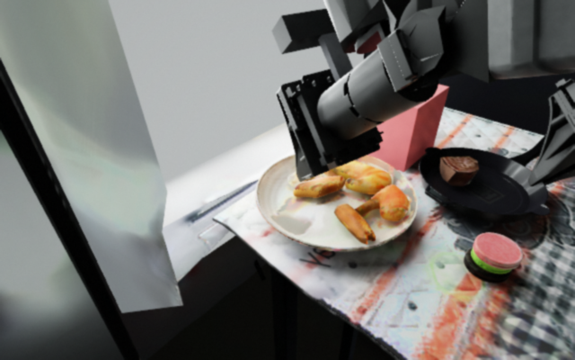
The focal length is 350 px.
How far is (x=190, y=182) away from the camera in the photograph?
533mm

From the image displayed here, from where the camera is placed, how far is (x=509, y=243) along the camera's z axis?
36.3 centimetres

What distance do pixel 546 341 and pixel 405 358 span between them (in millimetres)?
126

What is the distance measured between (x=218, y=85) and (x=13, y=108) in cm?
32.5

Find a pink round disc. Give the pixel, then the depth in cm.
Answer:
(497, 248), 35.7 cm

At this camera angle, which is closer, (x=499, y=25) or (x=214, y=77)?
(x=499, y=25)

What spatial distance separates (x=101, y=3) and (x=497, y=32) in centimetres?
24.0

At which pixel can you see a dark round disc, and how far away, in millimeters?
(490, 276), 350 millimeters

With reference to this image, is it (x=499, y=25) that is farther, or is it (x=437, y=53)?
(x=437, y=53)

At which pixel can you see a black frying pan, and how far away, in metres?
[507, 184], 0.478 metres

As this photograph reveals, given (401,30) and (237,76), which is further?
(237,76)

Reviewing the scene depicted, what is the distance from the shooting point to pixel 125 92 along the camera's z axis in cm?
27.3

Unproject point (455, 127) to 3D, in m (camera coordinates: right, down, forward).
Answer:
(0.295, -0.092, 0.623)

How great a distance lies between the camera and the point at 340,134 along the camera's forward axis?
0.353 m

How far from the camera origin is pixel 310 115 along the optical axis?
355mm

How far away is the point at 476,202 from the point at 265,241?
10.59 inches

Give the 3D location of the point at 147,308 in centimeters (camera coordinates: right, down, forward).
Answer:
(-19.2, 17.6, 48.7)

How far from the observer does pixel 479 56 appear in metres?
0.196

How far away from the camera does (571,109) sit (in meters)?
0.431

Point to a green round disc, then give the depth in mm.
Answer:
[480, 261], 357 mm

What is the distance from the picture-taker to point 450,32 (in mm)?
206
